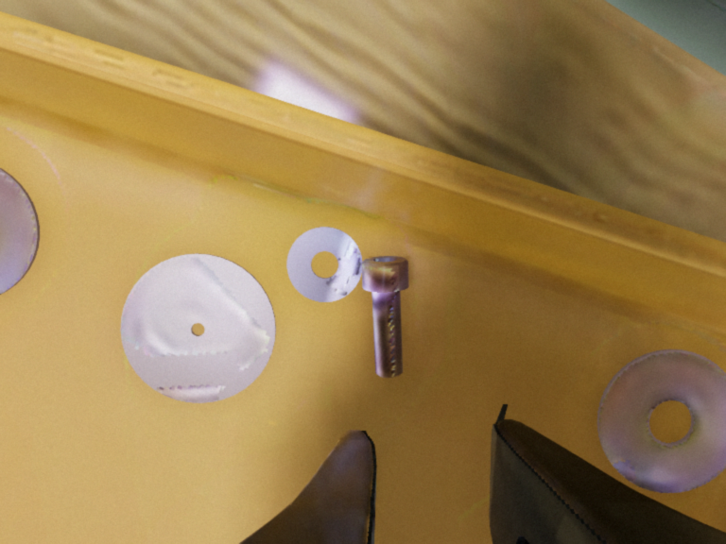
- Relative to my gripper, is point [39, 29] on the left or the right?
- left
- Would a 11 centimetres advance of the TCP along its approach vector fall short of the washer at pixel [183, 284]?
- no
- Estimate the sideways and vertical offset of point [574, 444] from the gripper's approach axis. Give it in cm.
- right 3.8 centimetres / down 2.9 centimetres
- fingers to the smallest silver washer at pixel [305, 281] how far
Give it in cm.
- 5.7 centimetres
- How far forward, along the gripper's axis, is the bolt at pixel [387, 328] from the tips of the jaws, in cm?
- 4.5 centimetres
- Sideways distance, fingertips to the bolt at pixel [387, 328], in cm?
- left 0.5 centimetres
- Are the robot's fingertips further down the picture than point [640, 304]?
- yes
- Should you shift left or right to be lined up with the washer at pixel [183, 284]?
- left
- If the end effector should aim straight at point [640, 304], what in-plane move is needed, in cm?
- right 5.0 centimetres / up 0.5 centimetres
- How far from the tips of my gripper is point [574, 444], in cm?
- 6.5 centimetres
